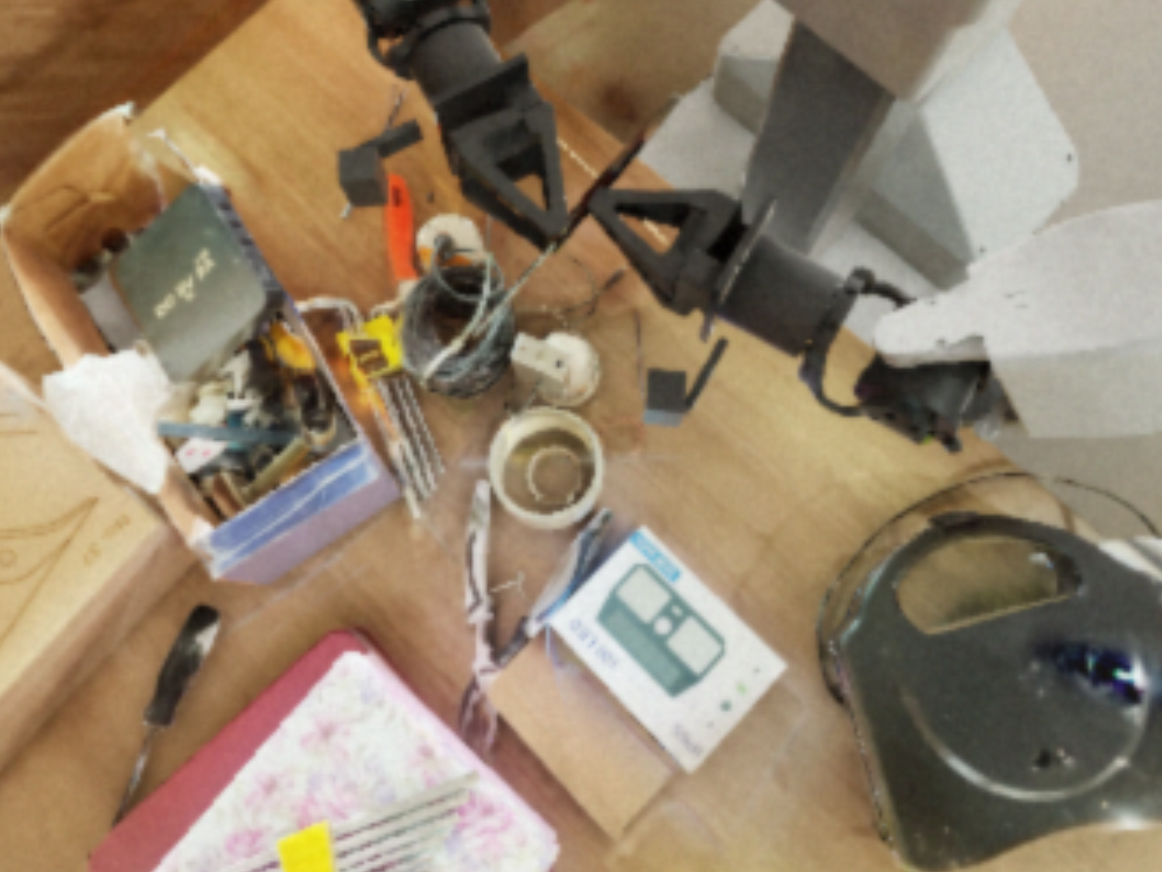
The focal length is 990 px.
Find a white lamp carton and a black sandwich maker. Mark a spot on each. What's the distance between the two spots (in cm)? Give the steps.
White lamp carton: at (670, 660), depth: about 69.6 cm
Black sandwich maker: at (1118, 698), depth: about 66.2 cm
Gap in the image plane: about 29.6 cm
Depth gap = 69.6 - 66.2 = 3.4 cm
Total distance = sqrt(gap in the image plane^2 + depth gap^2) = sqrt(29.6^2 + 3.4^2) = 29.8 cm
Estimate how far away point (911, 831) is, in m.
0.647
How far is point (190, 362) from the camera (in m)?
0.752
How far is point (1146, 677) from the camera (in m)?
0.668
